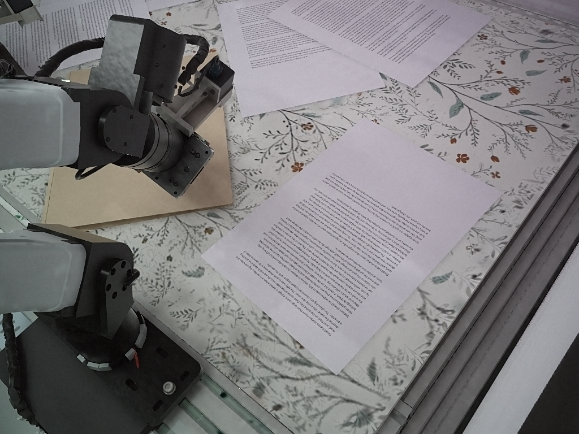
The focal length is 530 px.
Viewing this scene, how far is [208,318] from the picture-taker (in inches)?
22.47

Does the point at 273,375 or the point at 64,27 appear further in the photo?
the point at 64,27

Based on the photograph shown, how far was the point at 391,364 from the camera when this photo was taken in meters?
0.522

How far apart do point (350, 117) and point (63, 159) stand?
1.457ft

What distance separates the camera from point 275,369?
53.0 centimetres

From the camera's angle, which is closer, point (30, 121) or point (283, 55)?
point (30, 121)

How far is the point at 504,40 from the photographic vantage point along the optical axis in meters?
0.798

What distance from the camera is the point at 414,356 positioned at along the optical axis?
1.719 ft

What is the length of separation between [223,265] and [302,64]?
363 mm

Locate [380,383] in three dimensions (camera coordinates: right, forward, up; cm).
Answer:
(8.7, 51.1, -16.1)

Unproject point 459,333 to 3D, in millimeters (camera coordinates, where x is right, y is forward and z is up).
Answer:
(175, 547, -119)

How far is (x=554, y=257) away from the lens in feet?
2.008

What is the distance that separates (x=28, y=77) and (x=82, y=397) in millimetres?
303

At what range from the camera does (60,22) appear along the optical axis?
3.085 ft

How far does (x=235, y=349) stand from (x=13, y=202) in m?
0.377

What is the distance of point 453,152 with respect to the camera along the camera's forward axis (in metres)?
0.676

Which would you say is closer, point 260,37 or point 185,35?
point 185,35

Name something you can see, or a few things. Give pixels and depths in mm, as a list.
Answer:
- white printed paper (368,182): 658 mm
